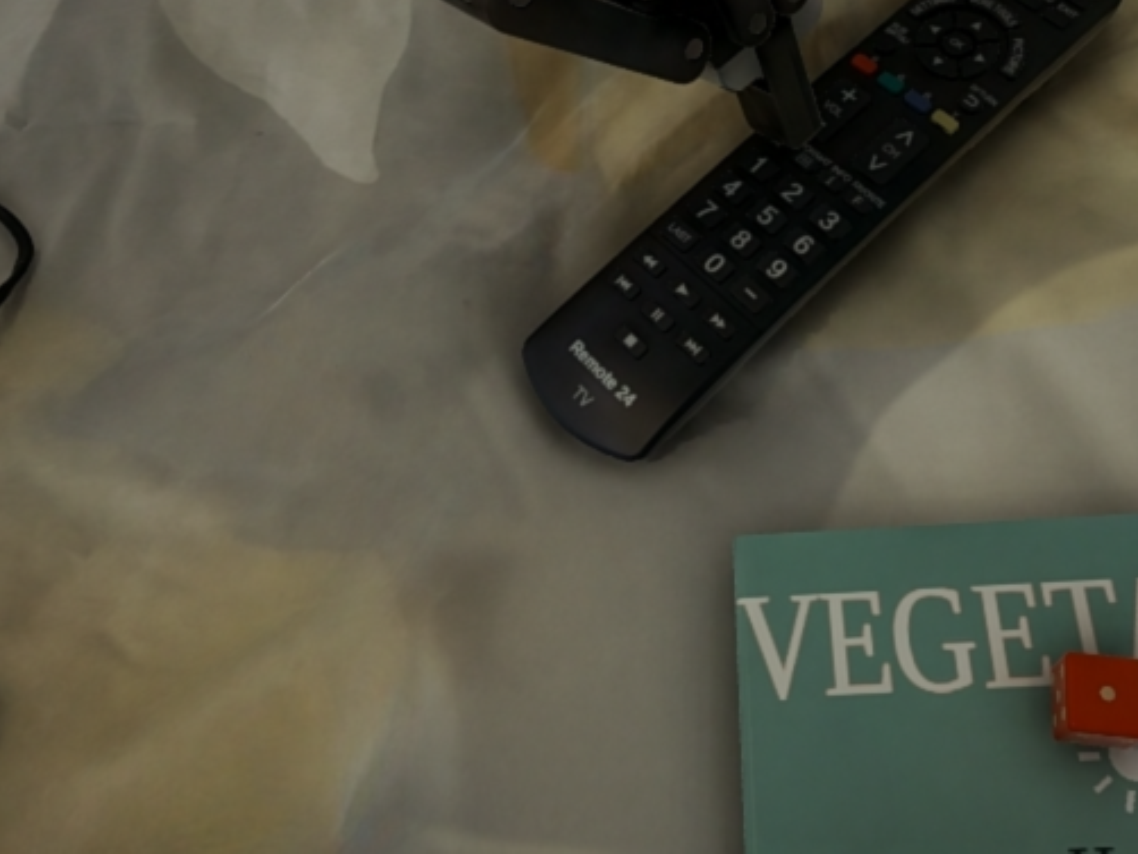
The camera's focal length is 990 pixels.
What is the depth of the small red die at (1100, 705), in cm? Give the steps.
True span ≈ 1.7 cm
Endpoints: (1100, 654), (1100, 744)
Span in the image = 744 - 654 = 90 px
Depth = focal length · true span / span in the image = 990 · 1.7 / 90 = 18.7 cm
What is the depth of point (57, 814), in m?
0.25
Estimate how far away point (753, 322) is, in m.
0.27
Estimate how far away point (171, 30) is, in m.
0.36
